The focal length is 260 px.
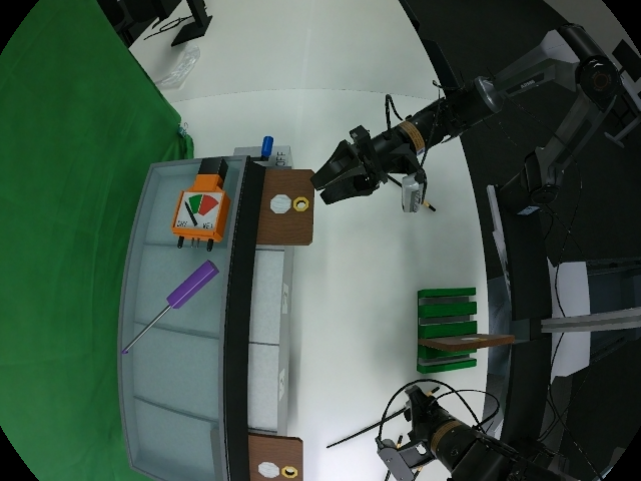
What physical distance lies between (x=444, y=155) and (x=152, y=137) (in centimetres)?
64.6

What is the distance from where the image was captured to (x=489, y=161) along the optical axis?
1400 millimetres

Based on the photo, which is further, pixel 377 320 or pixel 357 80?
pixel 357 80

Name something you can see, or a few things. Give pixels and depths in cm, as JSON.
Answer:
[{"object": "rack", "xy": [441, 321], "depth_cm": 42.0}, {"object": "meter", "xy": [201, 201], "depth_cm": 32.1}]

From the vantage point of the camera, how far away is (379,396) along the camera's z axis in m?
0.391

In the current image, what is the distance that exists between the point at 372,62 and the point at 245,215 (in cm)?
64.1

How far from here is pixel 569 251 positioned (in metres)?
1.209

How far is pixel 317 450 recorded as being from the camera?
361 millimetres

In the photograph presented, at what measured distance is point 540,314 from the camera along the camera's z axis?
1.325 feet

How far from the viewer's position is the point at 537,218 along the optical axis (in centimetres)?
46.8

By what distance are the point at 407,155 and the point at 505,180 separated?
5.082 ft

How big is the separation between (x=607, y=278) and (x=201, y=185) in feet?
3.853

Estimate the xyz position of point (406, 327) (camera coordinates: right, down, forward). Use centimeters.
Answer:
(15.5, 15.7, 42.7)

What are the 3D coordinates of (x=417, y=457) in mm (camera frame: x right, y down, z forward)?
(129, 289, 236)

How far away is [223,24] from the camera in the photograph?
75.9 cm

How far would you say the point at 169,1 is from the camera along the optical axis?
1.639 ft

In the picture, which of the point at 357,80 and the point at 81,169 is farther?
the point at 357,80
